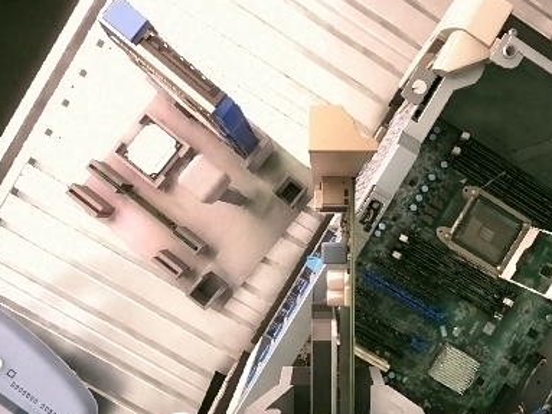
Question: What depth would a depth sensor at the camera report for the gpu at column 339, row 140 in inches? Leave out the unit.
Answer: 3.4

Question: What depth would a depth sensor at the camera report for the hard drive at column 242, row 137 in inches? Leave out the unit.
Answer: 12.2

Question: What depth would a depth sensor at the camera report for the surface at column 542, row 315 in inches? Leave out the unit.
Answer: 12.9

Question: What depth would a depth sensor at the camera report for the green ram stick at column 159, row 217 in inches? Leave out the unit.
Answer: 14.7

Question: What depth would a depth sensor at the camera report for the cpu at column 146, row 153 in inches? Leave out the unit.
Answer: 15.4

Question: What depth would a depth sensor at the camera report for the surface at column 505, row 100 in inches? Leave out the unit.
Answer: 10.8

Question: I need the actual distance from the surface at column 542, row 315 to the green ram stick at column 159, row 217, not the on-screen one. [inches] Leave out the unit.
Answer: 18.4

